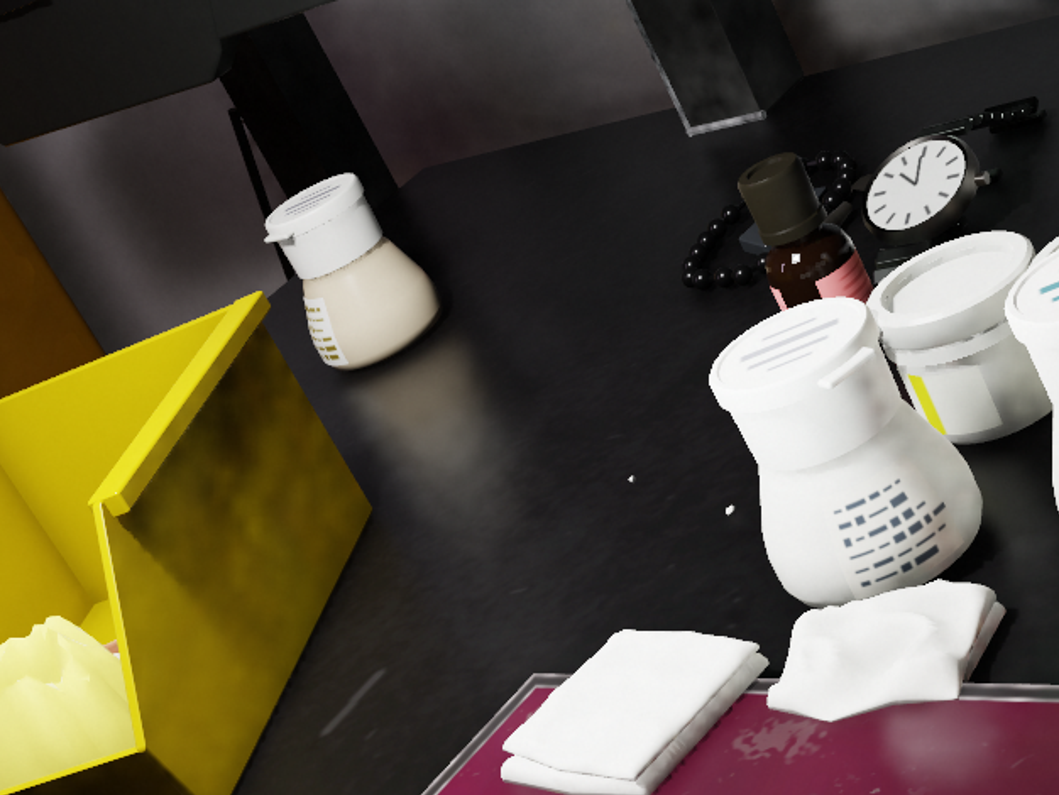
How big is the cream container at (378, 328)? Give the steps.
Real size ≈ 4.9 cm
Edge pixels: (311, 337), (427, 274)
Size in pixels = √((427 - 311)² + (337 - 274)²) = 132 px
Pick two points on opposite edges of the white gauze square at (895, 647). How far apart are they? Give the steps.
Real size ≈ 4.2 cm
Edge pixels: (785, 667), (979, 633)
Size in pixels = √((979 - 785)² + (667 - 633)²) = 197 px
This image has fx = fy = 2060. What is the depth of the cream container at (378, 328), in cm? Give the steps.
Distance from the camera = focal length × real size / size in pixels = 2060 × 4.9 / 132 = 76.5 cm
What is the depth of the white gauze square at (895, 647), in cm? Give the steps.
Distance from the camera = focal length × real size / size in pixels = 2060 × 4.2 / 197 = 43.9 cm
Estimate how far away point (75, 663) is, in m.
0.531
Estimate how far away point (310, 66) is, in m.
0.964
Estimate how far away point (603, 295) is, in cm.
71.4
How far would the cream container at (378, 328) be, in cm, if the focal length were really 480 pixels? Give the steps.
Distance from the camera = focal length × real size / size in pixels = 480 × 4.9 / 132 = 17.8 cm
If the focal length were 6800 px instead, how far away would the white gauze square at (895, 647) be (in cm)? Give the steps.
Distance from the camera = focal length × real size / size in pixels = 6800 × 4.2 / 197 = 145.0 cm
